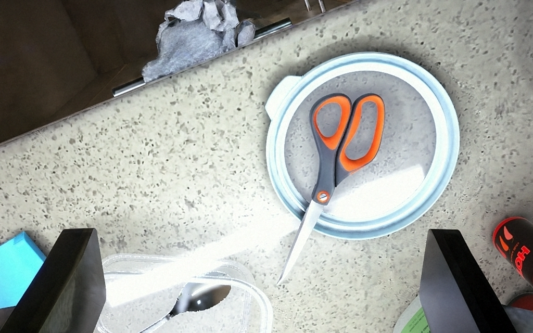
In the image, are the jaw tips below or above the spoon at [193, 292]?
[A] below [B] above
[B] above

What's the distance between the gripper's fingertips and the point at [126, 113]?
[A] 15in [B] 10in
[A] 15in

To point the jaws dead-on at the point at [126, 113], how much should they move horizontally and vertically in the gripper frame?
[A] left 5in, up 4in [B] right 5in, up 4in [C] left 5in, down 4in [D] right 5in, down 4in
[C] left 5in, down 4in

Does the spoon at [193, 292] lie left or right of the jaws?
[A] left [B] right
[A] left

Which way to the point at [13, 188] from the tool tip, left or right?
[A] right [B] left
[B] left

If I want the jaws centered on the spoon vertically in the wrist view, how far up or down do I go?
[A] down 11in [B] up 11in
[A] down 11in

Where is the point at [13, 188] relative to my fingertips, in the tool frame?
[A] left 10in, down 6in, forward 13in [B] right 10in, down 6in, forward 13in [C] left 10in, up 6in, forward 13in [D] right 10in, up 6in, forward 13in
[A] left 10in, down 6in, forward 13in

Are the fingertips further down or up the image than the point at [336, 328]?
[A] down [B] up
[B] up

